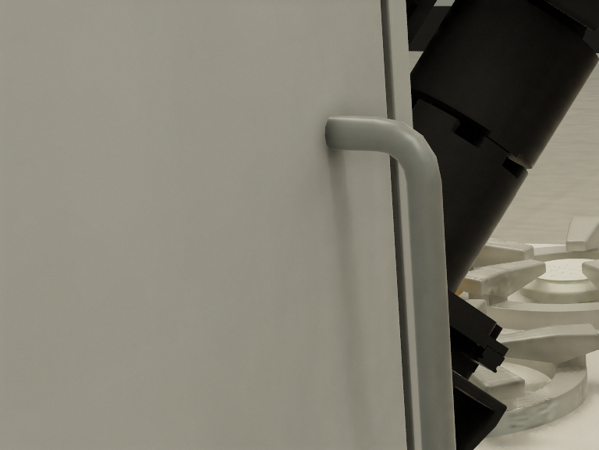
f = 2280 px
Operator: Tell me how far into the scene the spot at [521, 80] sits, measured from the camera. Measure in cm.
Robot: approximately 81.6 cm
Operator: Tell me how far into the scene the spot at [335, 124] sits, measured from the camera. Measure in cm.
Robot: approximately 59.0 cm
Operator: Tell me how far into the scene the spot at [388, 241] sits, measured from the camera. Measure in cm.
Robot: approximately 62.9 cm
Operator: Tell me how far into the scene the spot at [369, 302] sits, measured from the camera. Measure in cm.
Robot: approximately 62.0 cm
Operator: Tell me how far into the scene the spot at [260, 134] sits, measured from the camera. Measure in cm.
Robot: approximately 56.0 cm
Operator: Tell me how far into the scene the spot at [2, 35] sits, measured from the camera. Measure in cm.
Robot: approximately 46.0 cm
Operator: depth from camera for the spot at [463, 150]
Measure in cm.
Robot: approximately 81.3 cm
